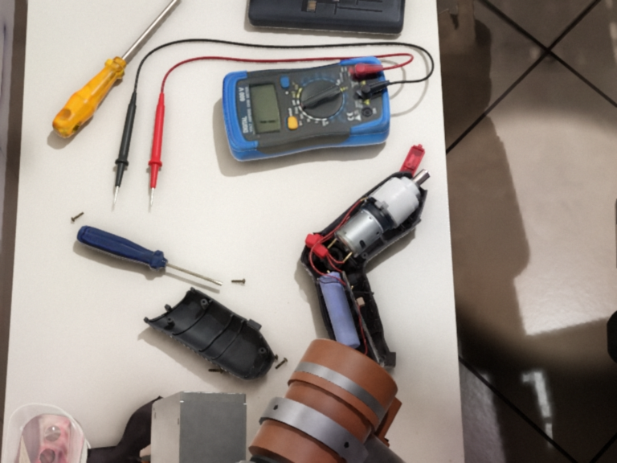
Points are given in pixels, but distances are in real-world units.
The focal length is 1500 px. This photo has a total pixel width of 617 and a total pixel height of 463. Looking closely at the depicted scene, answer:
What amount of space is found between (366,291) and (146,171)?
23.0 centimetres

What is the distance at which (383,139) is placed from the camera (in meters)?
1.32

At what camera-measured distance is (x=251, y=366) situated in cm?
125.7

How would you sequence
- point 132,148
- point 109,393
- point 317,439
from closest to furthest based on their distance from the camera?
point 317,439, point 109,393, point 132,148

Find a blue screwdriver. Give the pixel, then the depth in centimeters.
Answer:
(104, 239), 129.1 centimeters

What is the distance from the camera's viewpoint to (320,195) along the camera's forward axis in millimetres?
1318

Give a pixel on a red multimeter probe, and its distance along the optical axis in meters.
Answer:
[157,161], 1.323 meters

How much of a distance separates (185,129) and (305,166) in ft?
0.38

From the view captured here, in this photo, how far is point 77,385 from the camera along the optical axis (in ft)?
4.15

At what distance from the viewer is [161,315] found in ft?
4.19

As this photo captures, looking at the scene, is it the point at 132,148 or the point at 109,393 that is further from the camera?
the point at 132,148

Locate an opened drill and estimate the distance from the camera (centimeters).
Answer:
(349, 305), 127.5 centimeters

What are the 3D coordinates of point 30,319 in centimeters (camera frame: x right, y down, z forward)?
(-23.9, 7.6, 128.8)

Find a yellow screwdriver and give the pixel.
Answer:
[85, 108]

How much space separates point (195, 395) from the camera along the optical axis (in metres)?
0.95

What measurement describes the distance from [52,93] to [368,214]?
0.32 metres

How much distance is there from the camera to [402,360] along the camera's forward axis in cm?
125.9

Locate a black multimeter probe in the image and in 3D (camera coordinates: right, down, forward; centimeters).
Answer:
(124,152), at (-16.3, -7.0, 133.1)

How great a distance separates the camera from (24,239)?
131.5 centimetres

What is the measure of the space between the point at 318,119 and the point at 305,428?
0.55 meters

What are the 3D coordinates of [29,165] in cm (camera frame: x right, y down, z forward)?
(-25.0, -5.9, 134.2)

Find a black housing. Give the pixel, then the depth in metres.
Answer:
(188, 326), 1.273 metres

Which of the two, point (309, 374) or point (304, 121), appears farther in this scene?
point (304, 121)
